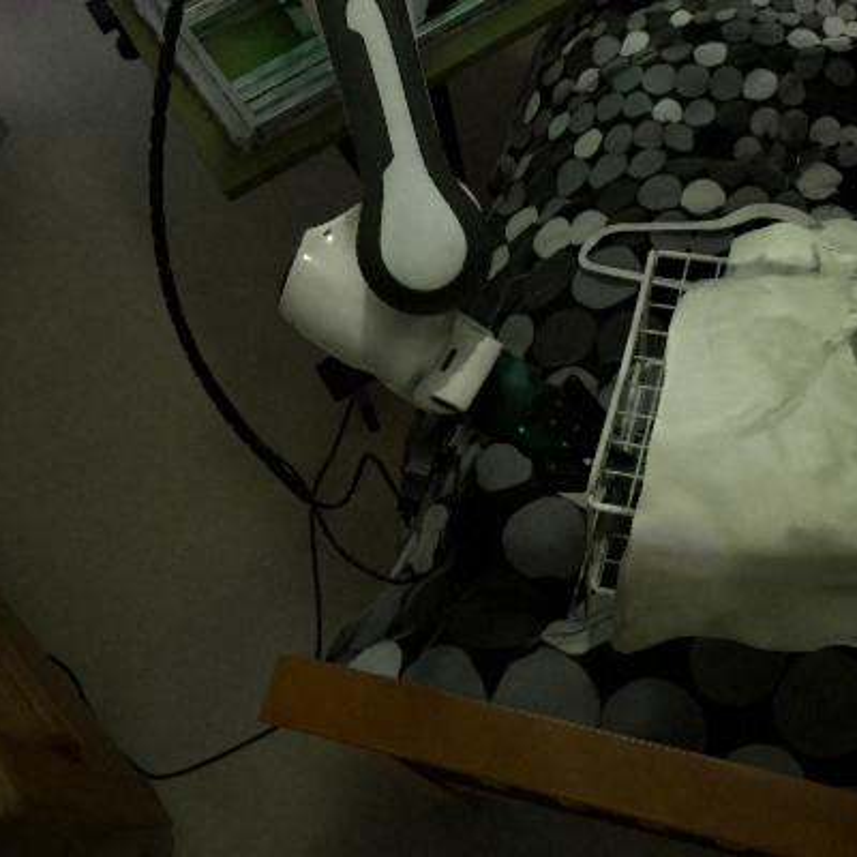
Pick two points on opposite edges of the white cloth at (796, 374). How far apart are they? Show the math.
True span ≈ 36.9 cm
Opposite edges: (769, 651), (811, 225)
Apparent span = √((811 - 769)² + (651 - 225)²) = 428 px
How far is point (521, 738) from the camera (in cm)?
102.6
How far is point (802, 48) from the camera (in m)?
1.449
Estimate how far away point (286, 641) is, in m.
2.022
